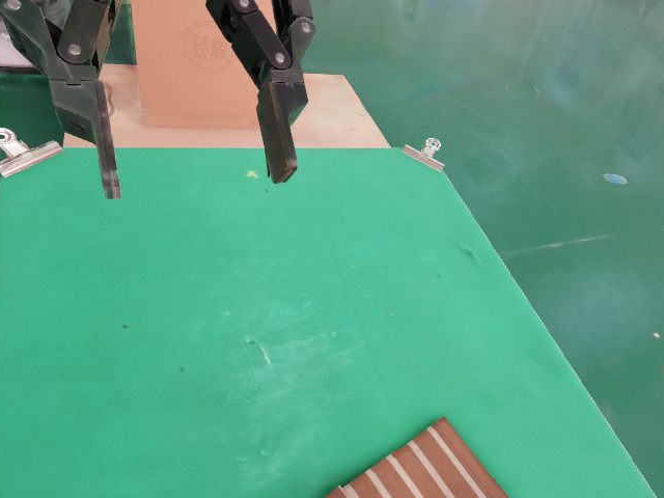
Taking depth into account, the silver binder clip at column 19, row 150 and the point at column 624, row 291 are 6 ft apart.
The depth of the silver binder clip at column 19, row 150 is 2 ft.
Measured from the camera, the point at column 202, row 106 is 5 ft away.
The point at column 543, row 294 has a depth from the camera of 5 ft.
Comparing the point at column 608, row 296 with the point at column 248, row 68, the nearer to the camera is the point at column 248, row 68.
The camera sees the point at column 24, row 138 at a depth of 5 ft.
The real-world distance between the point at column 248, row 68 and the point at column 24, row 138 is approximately 5 ft.
